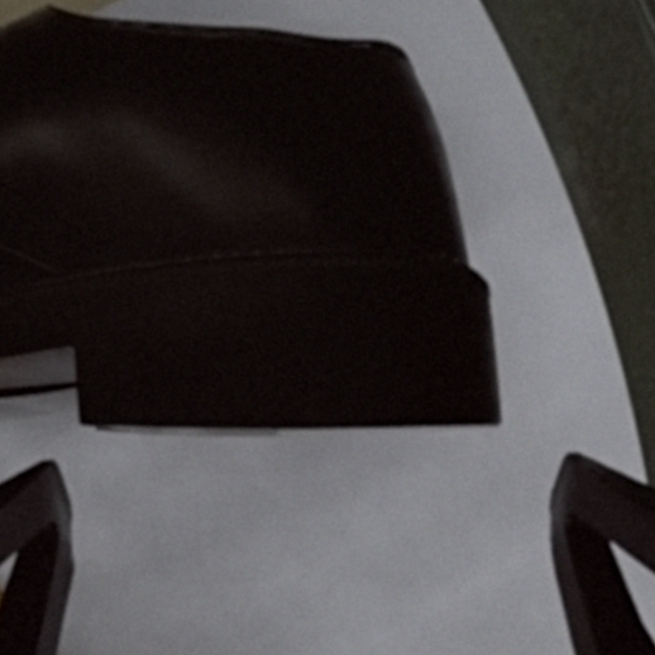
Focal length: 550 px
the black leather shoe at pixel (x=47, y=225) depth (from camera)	86mm
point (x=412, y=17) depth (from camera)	171mm
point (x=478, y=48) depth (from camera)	176mm
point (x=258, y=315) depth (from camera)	82mm
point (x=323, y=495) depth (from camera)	202mm
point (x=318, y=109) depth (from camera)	96mm
